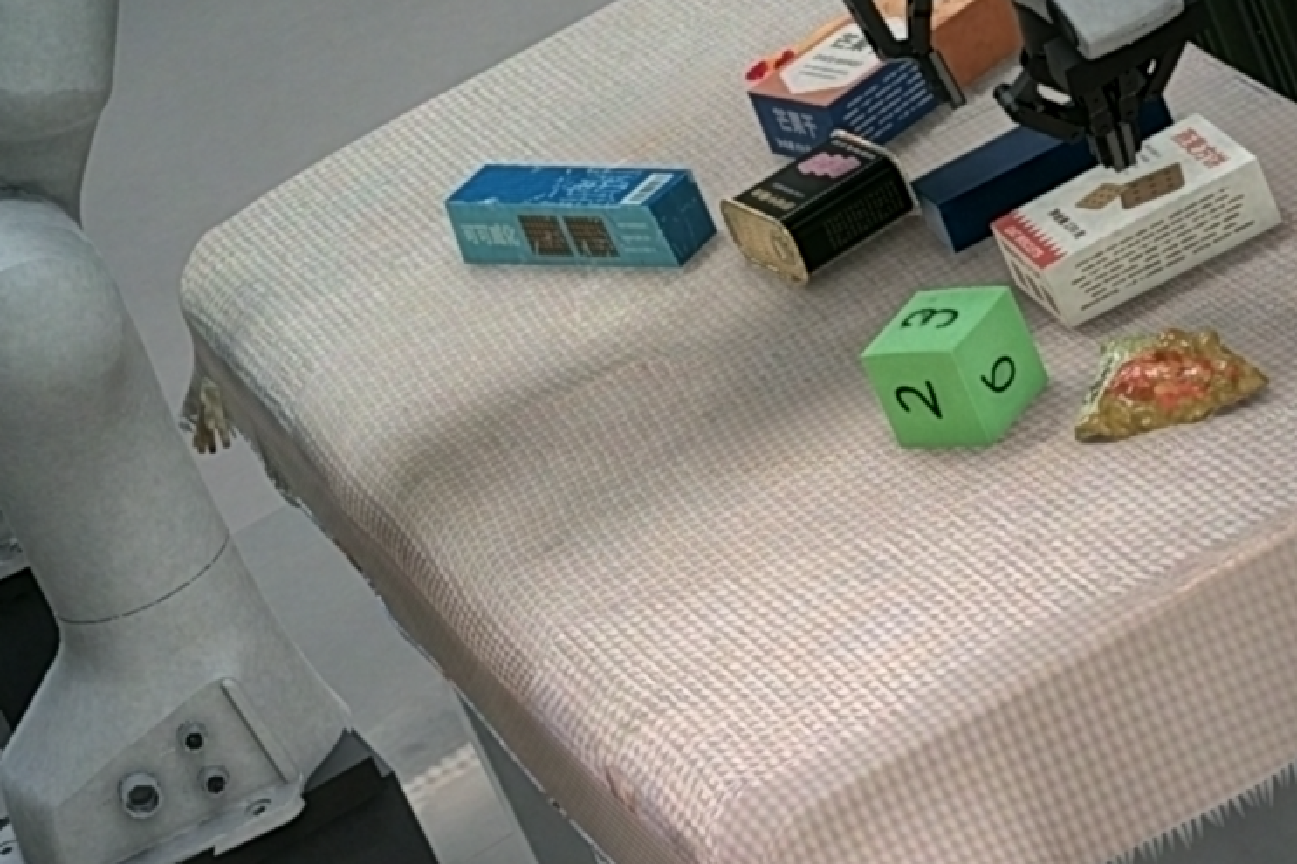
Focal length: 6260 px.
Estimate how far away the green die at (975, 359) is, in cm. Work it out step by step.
Real span ≈ 9.8 cm
Edge pixels: (879, 402), (1031, 335)
Span in pixels = √((1031 - 879)² + (402 - 335)²) = 166 px
Depth = focal length · real span / span in pixels = 6260 · 9.8 / 166 = 369.6 cm
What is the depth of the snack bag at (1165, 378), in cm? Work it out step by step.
Real span ≈ 5.5 cm
Edge pixels: (1156, 337), (1176, 425)
Span in pixels = √((1176 - 1156)² + (425 - 337)²) = 90 px
Depth = focal length · real span / span in pixels = 6260 · 5.5 / 90 = 382.6 cm
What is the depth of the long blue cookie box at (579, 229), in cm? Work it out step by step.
Real span ≈ 6.7 cm
Edge pixels: (579, 266), (581, 165)
Span in pixels = √((581 - 579)² + (266 - 165)²) = 101 px
Depth = focal length · real span / span in pixels = 6260 · 6.7 / 101 = 415.3 cm
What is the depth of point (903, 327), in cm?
368.2
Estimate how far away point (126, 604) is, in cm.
352.2
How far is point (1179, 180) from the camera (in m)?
3.763
